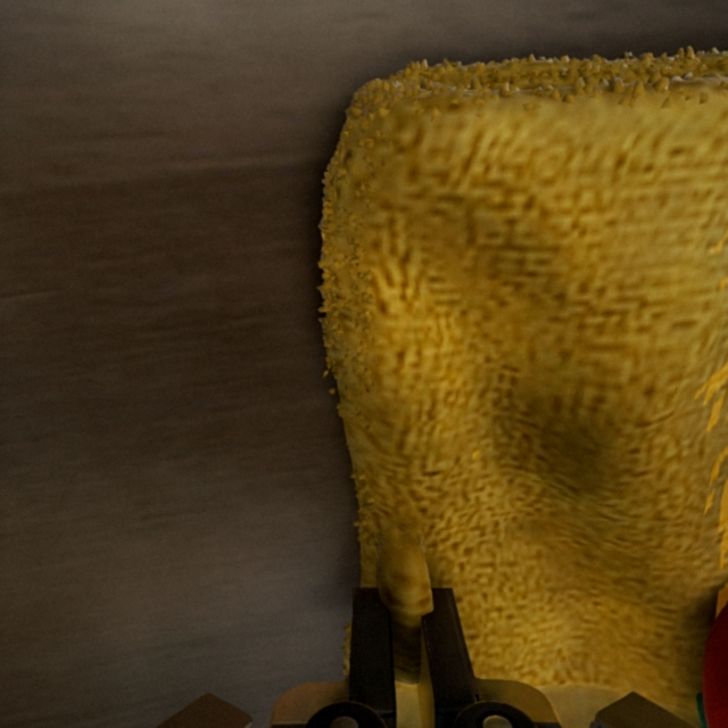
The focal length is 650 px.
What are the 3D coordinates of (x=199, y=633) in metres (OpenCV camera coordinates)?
(-0.035, 0.058, 0.139)

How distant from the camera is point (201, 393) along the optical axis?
0.12 m

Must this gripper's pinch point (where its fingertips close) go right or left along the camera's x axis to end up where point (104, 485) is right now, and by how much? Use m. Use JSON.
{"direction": "left", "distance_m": 0.058}

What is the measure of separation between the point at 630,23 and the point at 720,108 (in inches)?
1.75

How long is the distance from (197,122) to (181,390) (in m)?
0.05

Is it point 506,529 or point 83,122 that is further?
point 506,529

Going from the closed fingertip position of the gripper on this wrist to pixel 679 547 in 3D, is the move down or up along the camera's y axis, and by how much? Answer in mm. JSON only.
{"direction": "up", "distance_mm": 21}

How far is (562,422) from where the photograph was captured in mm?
111

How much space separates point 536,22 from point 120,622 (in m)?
0.14

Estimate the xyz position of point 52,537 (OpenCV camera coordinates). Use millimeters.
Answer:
(-61, 34, 126)

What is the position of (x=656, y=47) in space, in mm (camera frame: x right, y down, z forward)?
(55, -59, 120)

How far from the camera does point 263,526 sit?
13.4cm

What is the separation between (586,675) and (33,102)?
0.520 feet

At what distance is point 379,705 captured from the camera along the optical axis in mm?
98

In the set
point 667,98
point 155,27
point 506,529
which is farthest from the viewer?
point 506,529

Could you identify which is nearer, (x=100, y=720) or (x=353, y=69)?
(x=353, y=69)

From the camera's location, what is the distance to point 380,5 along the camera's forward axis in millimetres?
109

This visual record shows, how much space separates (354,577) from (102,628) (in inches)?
2.09

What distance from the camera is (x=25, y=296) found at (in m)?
0.11

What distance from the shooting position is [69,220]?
0.360 feet

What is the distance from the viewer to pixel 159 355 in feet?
0.39

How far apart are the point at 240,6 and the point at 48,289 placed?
0.06 m

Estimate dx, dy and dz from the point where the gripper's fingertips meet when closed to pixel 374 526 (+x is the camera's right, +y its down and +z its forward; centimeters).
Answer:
(-0.5, -2.2, -0.1)

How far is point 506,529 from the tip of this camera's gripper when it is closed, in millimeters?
30

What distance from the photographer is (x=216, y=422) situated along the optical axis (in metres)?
0.12

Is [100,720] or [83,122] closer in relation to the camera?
[83,122]

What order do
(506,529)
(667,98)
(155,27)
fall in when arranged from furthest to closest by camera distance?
(506,529) > (155,27) > (667,98)
